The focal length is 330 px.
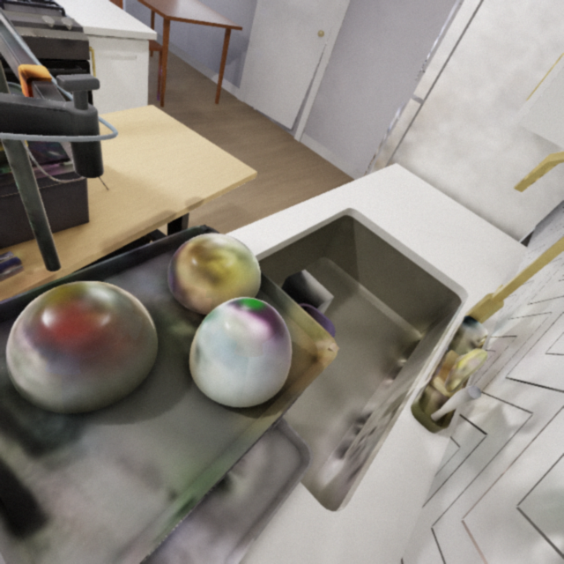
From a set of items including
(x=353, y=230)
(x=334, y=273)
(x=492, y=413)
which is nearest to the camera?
(x=492, y=413)

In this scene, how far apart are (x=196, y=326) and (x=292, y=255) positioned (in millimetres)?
679

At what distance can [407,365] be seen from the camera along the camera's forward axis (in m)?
0.956

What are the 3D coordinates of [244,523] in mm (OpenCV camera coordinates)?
(-47, 305, 417)

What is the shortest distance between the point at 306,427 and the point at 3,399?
2.218 feet

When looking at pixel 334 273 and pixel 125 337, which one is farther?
pixel 334 273

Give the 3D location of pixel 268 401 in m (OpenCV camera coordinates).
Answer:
(-0.013, 0.110, 0.303)

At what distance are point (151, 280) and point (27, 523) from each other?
8.45 inches

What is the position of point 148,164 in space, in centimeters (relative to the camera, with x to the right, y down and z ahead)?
(-47.9, -42.2, 118.3)

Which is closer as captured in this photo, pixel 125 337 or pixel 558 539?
pixel 125 337

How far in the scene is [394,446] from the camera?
57.0 centimetres

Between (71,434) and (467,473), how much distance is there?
0.513 meters

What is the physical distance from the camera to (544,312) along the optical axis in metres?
0.684

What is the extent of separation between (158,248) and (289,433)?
330 mm

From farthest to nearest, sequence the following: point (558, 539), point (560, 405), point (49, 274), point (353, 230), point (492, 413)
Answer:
point (353, 230) > point (49, 274) > point (492, 413) > point (560, 405) > point (558, 539)

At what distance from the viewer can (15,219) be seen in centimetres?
76.6

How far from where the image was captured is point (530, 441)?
1.360 feet

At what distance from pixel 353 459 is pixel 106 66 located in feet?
6.657

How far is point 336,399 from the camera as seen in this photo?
884 millimetres

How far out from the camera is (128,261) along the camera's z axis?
1.176ft

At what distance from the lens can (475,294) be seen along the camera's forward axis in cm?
97.2

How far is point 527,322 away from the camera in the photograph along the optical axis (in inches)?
28.30

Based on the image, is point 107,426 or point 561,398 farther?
point 561,398
